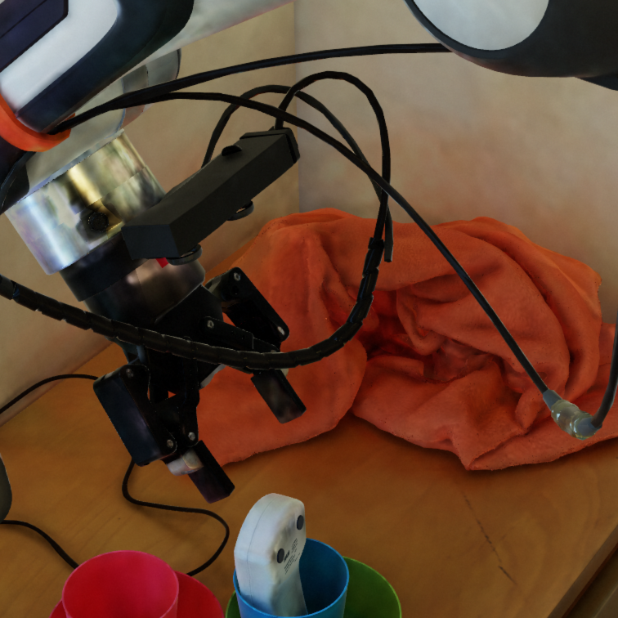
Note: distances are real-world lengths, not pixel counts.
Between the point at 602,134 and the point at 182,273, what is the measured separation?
22.80 inches

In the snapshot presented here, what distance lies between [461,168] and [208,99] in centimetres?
78.0

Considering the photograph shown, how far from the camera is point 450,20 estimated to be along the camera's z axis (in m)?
0.556

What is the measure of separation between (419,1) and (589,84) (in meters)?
0.870

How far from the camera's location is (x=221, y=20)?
0.719 meters

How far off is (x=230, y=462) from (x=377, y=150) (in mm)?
432

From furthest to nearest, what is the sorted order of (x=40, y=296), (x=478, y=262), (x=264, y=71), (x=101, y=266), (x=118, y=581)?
(x=264, y=71) > (x=478, y=262) > (x=118, y=581) > (x=101, y=266) > (x=40, y=296)

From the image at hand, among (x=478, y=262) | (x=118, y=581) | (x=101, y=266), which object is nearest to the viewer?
(x=101, y=266)

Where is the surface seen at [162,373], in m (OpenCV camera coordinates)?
(-0.089, 0.039, 0.975)

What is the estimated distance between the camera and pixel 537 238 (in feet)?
4.997

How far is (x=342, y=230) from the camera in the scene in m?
1.334

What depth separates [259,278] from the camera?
52.42 inches

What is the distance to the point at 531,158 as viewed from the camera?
148.2 centimetres

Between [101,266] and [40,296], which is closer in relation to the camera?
[40,296]

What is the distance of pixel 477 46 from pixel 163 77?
14.44 inches

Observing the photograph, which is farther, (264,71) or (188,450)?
(264,71)

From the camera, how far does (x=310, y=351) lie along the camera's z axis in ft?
3.233

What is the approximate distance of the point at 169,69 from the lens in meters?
0.899

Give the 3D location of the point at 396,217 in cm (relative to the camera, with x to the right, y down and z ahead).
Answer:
(8.8, -9.2, 161.8)

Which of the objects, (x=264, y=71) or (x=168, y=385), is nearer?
(x=168, y=385)

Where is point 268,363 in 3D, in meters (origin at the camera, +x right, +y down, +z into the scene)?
(-0.024, 0.033, 0.971)

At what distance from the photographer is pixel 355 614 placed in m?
1.137

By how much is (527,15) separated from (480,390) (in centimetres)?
77.5
